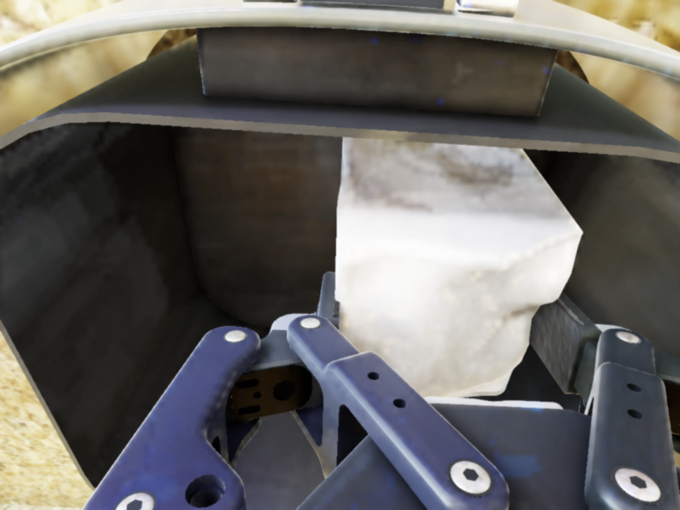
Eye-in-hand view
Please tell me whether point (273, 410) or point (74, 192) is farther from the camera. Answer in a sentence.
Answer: Point (74, 192) is the more distant one.
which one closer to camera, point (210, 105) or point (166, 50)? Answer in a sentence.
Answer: That would be point (210, 105).
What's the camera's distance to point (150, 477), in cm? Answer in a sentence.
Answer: It's 7.0 centimetres away.
